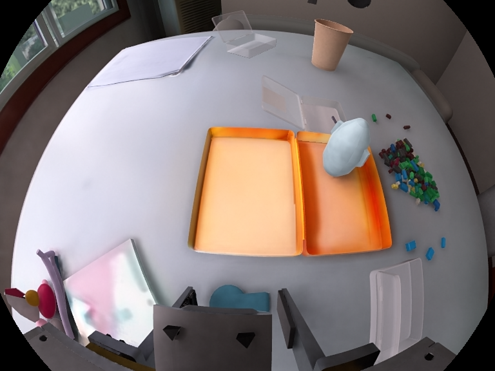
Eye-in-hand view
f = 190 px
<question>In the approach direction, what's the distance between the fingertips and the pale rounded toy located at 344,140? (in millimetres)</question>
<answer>5 mm from the fingertips.</answer>
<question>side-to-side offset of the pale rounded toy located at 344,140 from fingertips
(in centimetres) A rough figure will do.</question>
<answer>9 cm right, roughly.</answer>
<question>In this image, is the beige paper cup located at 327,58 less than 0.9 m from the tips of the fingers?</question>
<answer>yep</answer>
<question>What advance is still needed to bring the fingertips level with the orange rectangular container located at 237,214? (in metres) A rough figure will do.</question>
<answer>0.04 m.</answer>
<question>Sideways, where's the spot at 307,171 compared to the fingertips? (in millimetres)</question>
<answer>Best guess: 71 mm right.</answer>
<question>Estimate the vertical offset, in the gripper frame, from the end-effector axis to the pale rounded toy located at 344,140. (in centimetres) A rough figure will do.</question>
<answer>It's 13 cm up.</answer>
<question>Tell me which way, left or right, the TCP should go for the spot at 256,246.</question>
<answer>Right for the spot at 256,246.</answer>
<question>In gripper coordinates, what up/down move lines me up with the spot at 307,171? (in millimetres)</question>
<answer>The gripper should go 107 mm up.</answer>
